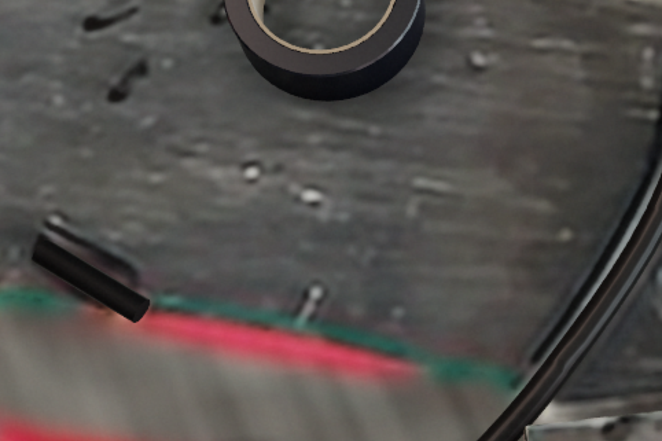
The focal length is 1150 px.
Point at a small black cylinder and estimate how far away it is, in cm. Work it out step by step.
Location: (67, 263)
Opposite edges: (37, 248), (145, 313)
Size in pixels = sqrt((145 - 37)^2 + (313 - 248)^2) = 126 px
Real size ≈ 3.0 cm
Depth = focal length * real size / size in pixels = 1150 * 3.0 / 126 = 27.4 cm
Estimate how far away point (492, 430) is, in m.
0.257
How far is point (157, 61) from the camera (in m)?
0.288
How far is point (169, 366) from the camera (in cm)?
26.7
